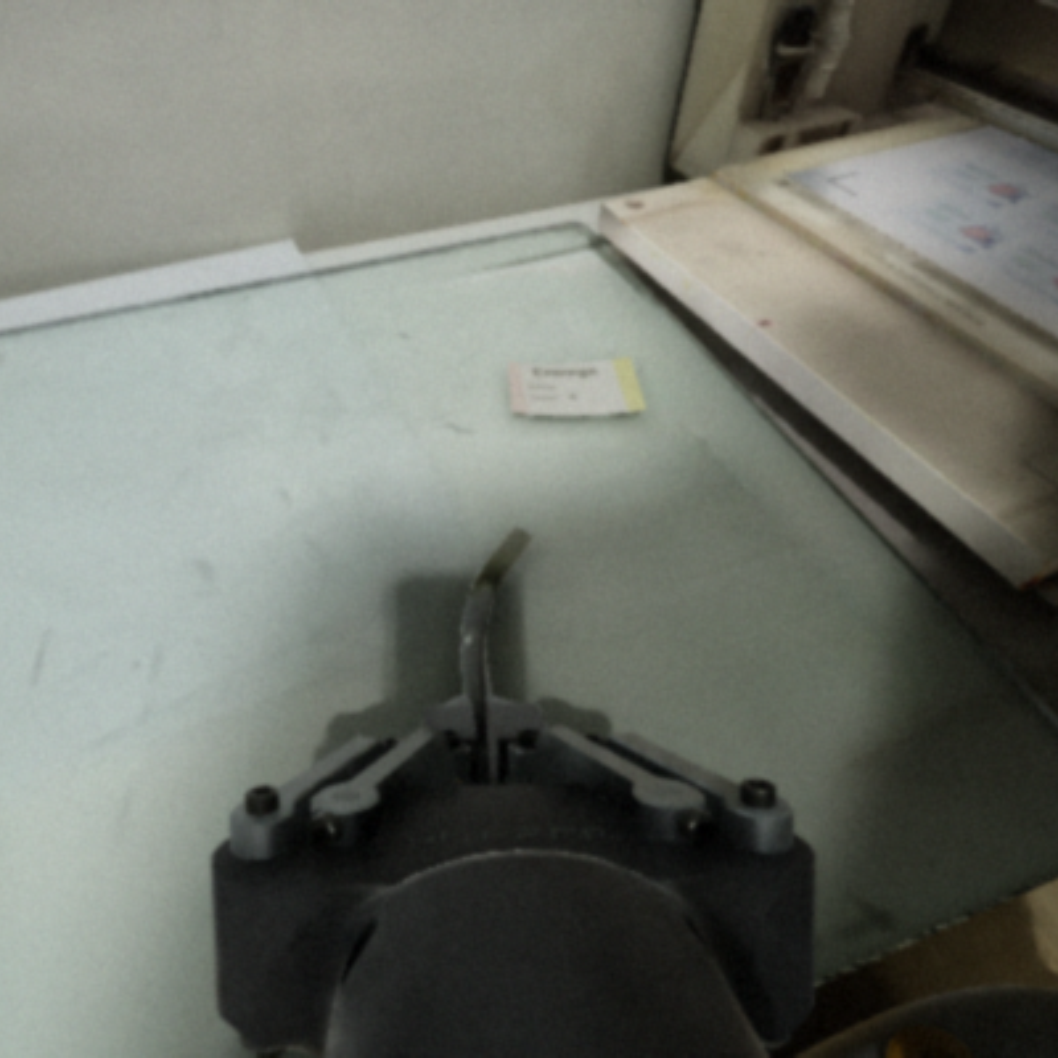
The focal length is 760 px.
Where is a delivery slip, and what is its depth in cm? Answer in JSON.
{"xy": [556, 395], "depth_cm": 34.0}
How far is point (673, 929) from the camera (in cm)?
8.2
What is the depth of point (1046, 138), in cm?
39.3
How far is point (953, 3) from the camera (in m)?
0.435
